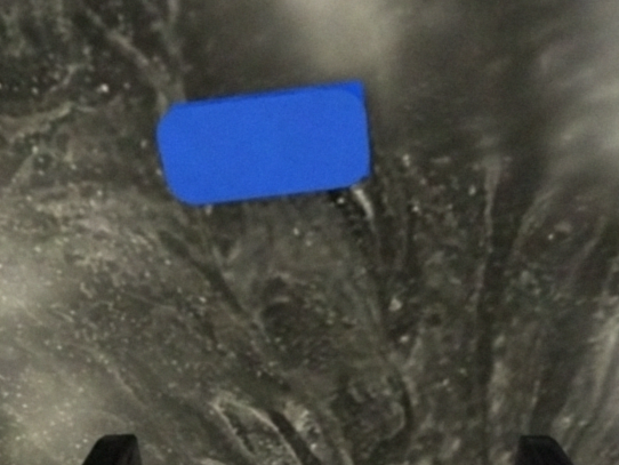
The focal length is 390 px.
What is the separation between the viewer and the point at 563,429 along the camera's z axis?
0.21 m

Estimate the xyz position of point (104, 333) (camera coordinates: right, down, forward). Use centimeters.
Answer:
(-10.2, 5.0, 20.0)

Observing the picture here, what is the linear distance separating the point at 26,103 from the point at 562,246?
244 millimetres

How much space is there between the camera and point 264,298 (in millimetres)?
192

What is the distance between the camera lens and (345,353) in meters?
0.20

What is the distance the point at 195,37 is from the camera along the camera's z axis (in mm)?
154

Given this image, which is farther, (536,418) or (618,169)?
(536,418)

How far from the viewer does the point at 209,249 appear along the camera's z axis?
0.18 m

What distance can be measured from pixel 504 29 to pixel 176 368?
0.22 meters

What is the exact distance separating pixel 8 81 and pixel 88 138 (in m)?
0.04

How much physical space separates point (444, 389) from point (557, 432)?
7.1 cm

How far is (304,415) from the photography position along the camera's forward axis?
0.21 meters

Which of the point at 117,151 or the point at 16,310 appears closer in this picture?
the point at 117,151

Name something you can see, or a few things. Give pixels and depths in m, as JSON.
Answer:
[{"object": "small blue block", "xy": [199, 171], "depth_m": 0.113}]

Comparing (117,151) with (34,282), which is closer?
(117,151)

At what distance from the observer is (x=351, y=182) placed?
0.11 metres

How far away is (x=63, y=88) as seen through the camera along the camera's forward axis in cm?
16.2

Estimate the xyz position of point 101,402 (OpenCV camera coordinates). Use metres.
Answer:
(-0.110, 0.090, 0.214)
